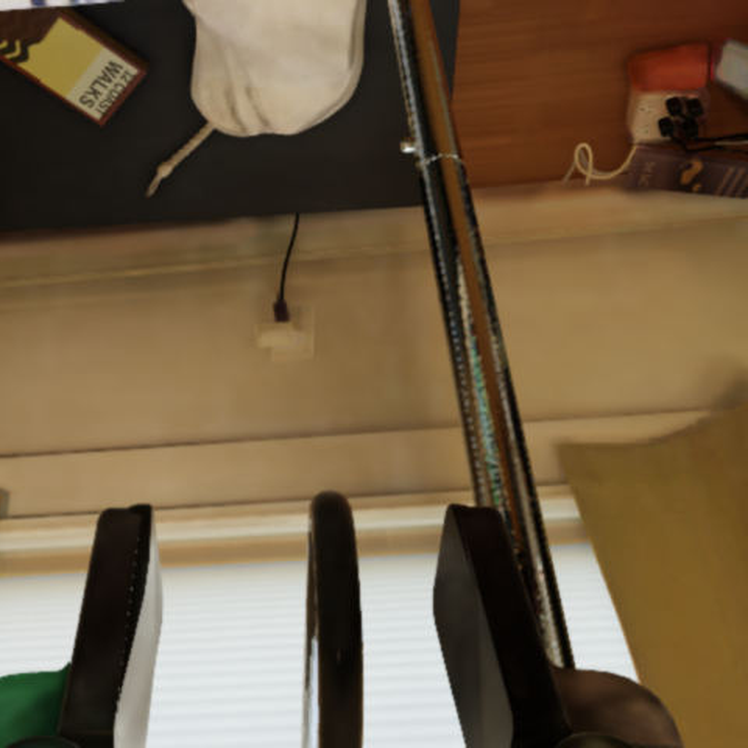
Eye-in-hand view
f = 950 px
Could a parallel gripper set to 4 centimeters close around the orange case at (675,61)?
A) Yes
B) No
B
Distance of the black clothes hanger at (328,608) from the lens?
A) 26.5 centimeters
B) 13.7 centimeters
B
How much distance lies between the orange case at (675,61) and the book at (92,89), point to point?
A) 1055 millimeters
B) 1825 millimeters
A
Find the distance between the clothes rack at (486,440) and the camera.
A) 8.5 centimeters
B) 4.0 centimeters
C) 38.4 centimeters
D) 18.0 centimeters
C
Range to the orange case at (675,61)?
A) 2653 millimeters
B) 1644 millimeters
B
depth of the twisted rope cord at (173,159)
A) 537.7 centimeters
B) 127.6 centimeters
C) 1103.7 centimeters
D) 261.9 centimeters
B
